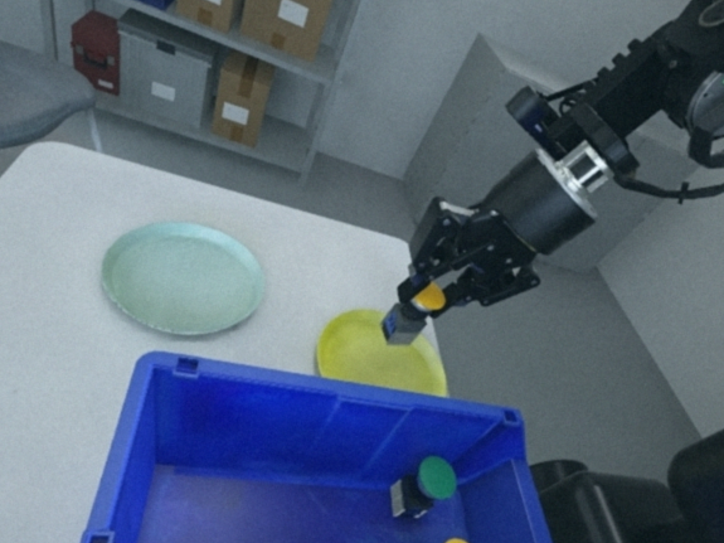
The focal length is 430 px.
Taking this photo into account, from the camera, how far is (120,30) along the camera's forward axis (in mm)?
1673

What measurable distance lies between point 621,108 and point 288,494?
1.433 ft

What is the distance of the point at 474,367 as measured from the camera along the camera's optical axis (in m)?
1.724

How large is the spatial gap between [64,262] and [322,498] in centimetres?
40.1

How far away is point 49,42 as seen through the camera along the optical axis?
1635 millimetres

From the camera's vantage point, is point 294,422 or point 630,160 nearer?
point 630,160

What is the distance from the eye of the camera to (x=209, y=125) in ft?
6.574

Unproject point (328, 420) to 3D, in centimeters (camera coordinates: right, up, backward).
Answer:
(-2.8, -12.7, -35.7)

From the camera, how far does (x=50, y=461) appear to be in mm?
375

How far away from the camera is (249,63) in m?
1.918

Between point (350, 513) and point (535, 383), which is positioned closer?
point (350, 513)

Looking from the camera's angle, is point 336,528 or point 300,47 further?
point 300,47

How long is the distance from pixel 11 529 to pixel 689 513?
23.27 inches

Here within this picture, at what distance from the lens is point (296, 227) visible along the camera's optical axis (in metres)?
0.729

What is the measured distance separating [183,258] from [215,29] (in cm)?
144.0

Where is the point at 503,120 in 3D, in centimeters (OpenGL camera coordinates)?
(61.4, 64.5, -188.0)

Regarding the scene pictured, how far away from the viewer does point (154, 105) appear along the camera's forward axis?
6.144 ft
